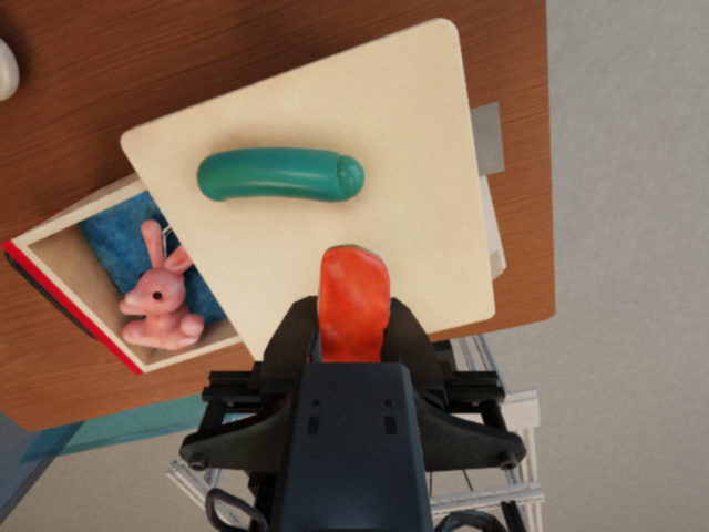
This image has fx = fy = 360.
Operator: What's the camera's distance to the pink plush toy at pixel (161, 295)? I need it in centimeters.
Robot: Close to 22.1 cm.
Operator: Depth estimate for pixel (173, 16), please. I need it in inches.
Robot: I'd say 8.6 in.
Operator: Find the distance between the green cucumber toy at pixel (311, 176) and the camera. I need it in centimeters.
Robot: Its depth is about 14.3 cm.
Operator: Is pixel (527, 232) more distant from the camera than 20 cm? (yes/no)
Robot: yes
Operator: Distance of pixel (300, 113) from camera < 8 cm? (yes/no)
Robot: no
